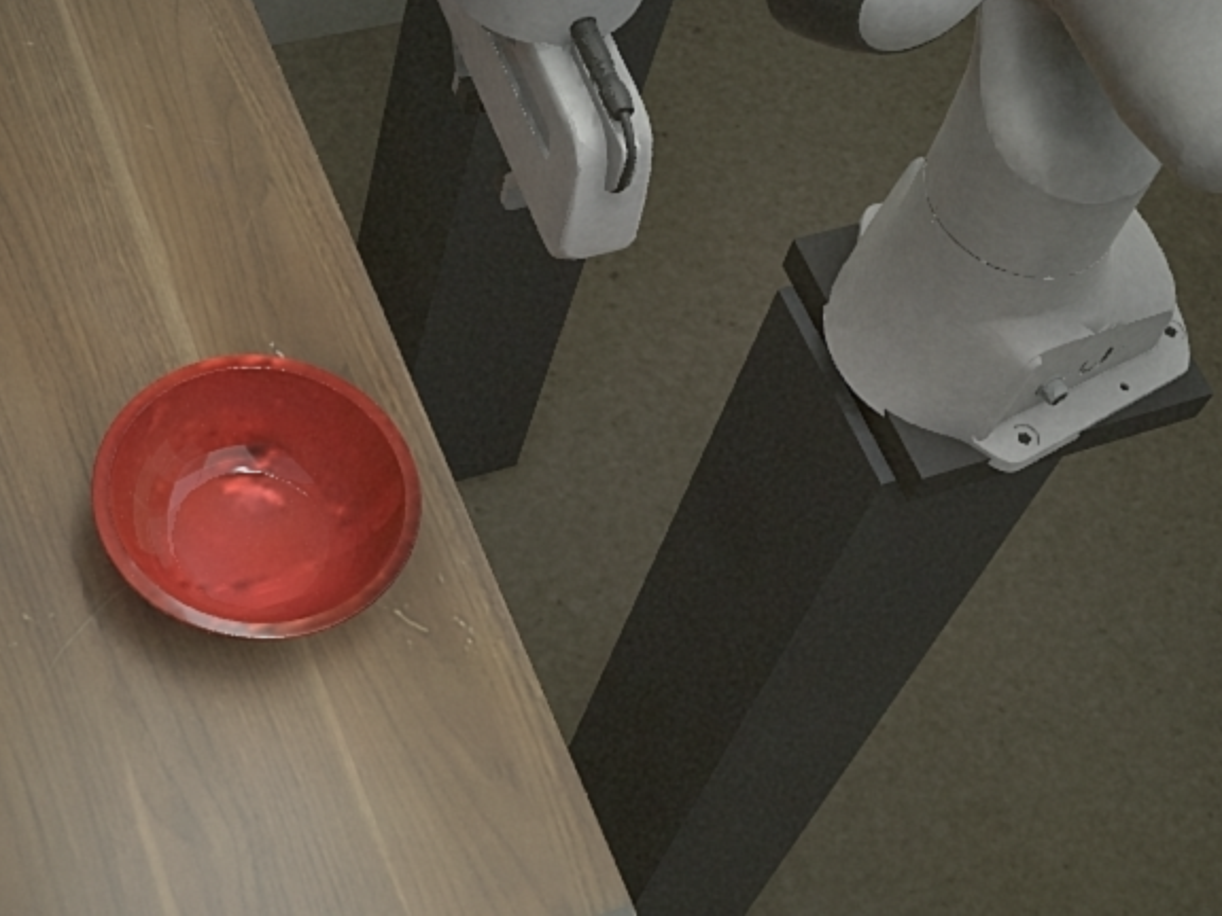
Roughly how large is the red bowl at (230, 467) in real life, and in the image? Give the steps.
True size ≈ 16.7 cm
Opposite edges: (91, 497), (422, 497)
Size in pixels = 422 - 91 = 331 px
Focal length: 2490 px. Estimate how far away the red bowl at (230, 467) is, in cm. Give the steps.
Depth = focal length × true size / size in pixels = 2490 × 16.7 / 331 = 125.6 cm
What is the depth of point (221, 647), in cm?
127.3
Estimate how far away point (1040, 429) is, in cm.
142.1
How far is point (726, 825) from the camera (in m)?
1.88
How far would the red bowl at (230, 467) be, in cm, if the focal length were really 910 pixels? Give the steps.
Depth = focal length × true size / size in pixels = 910 × 16.7 / 331 = 45.9 cm
